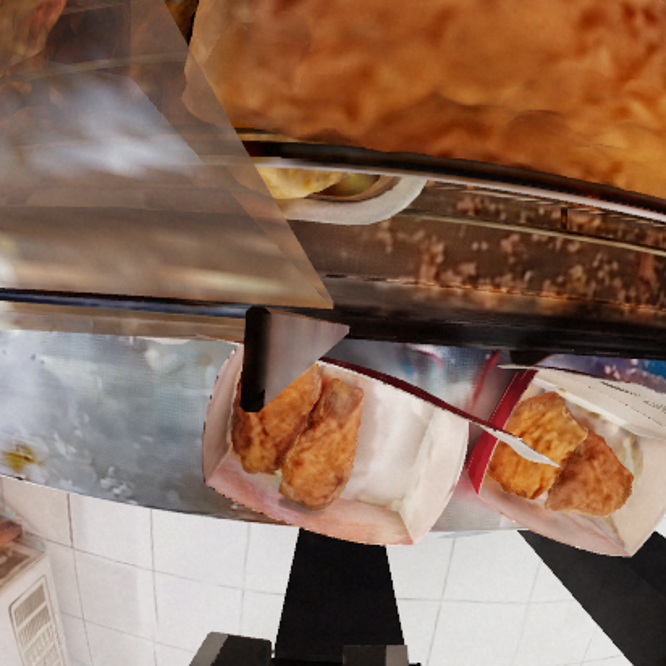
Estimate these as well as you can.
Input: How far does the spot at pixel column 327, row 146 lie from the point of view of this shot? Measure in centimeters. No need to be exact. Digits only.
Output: 8
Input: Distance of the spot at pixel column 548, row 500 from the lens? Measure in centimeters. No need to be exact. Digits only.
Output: 36
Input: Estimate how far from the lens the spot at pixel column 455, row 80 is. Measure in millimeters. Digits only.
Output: 61
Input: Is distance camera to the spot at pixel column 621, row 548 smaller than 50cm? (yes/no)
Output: Yes
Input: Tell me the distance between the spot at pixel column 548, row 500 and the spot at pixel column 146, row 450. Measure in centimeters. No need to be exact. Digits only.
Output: 37
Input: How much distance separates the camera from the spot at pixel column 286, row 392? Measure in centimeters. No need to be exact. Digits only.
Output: 35
